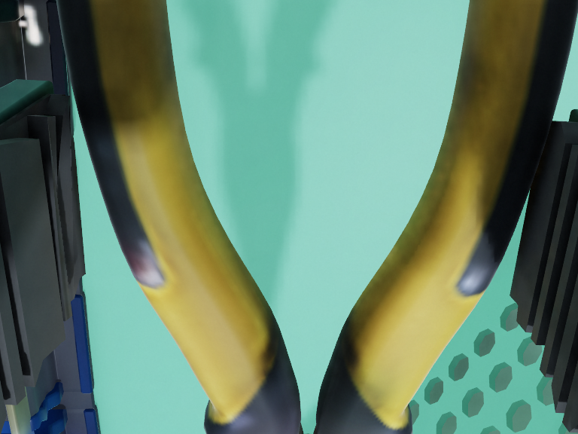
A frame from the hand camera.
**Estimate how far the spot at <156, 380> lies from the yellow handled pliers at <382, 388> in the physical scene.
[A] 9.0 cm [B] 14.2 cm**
B

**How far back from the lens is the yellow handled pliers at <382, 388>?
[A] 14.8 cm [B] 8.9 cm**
B

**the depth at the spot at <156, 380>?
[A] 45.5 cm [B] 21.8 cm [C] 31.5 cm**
B

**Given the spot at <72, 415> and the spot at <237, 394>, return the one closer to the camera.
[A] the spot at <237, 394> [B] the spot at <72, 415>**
A

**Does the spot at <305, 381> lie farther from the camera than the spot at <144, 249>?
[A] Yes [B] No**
A

